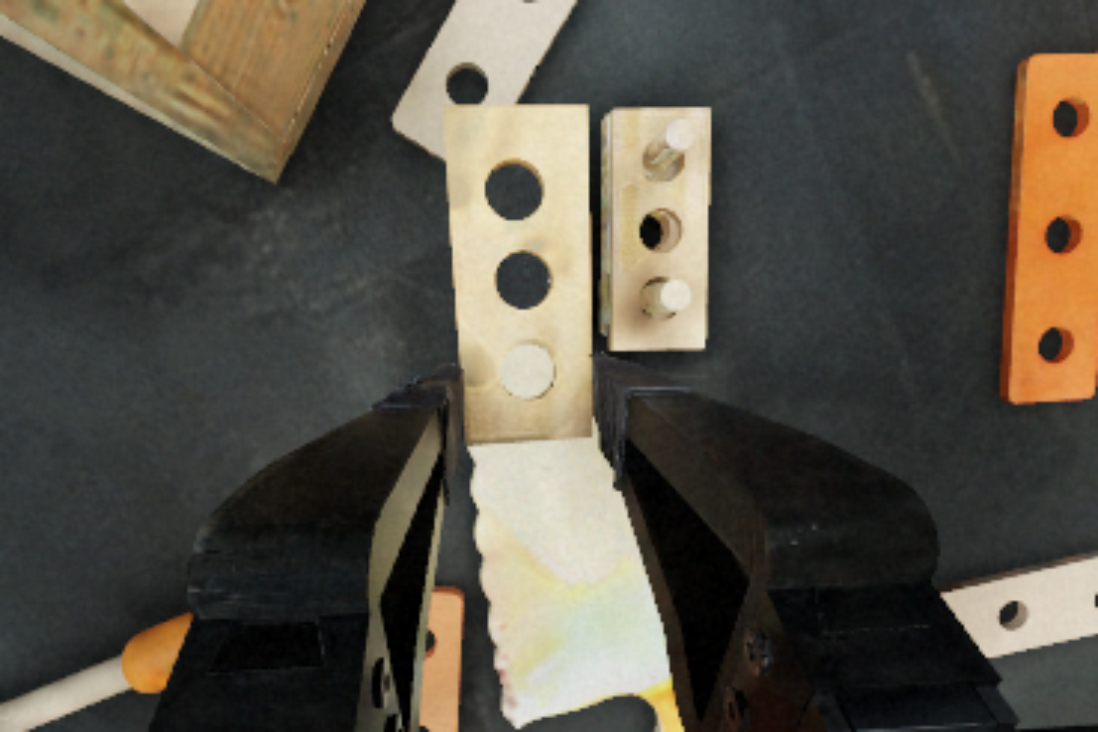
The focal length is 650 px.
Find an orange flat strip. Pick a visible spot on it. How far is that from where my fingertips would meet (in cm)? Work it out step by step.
Where the fingertips would meet: pixel (525, 366), depth ≈ 14.5 cm
Orange flat strip: pixel (1039, 296), depth ≈ 21.3 cm
Forward = object depth - fingertip depth = 21.3 - 14.5 = 6.8 cm
Right of the fingertips ≈ 17.0 cm
Down from the fingertips ≈ -2.7 cm
Straight-line distance = √(forward² + right² + down²) = √(6.8² + 17.0² + (-2.7)²) = 18.5 cm
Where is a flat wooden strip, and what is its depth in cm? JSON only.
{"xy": [492, 25], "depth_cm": 19.2}
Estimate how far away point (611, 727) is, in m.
0.23
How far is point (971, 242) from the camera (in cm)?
21.4
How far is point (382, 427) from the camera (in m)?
0.10
